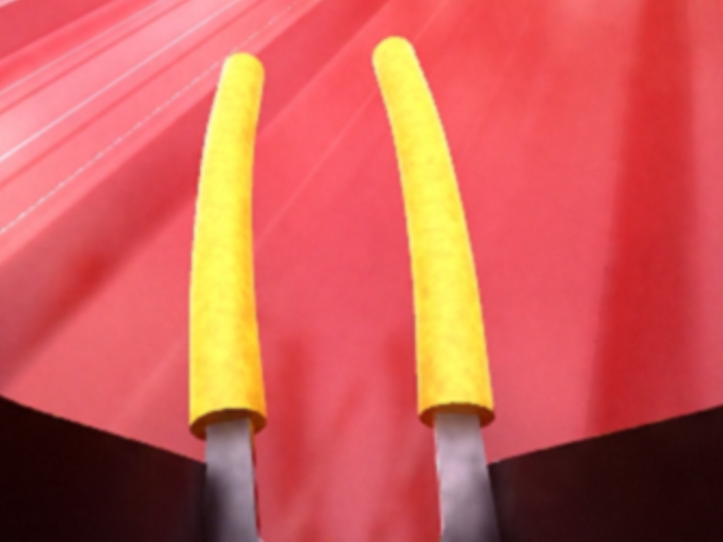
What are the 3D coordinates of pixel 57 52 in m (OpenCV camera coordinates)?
(-0.253, -0.181, 0.417)

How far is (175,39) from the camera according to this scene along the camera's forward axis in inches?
16.72

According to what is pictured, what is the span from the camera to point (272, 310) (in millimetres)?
212

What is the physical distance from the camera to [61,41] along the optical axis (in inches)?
17.02

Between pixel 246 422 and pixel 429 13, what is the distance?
16.52 inches

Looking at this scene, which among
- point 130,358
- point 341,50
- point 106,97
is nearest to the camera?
point 130,358

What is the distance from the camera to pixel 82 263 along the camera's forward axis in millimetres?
220

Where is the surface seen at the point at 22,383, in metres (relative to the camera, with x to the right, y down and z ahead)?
(-0.128, 0.043, 0.189)

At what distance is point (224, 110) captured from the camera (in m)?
0.158

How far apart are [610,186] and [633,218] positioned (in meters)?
0.036

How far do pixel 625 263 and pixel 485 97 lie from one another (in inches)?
6.25

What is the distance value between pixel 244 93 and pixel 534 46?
28.4cm

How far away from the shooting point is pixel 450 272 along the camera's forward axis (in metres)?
0.119

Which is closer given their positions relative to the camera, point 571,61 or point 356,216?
point 356,216

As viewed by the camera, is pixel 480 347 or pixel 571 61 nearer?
pixel 480 347

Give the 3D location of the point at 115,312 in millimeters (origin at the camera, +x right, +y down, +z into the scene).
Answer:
(-104, 18, 213)

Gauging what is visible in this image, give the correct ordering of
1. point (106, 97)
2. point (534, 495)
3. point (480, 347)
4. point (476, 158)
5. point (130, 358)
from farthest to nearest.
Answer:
point (106, 97) → point (476, 158) → point (130, 358) → point (480, 347) → point (534, 495)

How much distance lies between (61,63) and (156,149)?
218 mm

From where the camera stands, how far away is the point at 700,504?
46mm

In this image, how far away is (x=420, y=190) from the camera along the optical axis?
0.137 meters

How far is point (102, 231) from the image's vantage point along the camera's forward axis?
9.05 inches

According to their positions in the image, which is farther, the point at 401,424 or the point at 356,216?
the point at 356,216

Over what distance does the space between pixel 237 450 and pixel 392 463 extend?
0.082 m
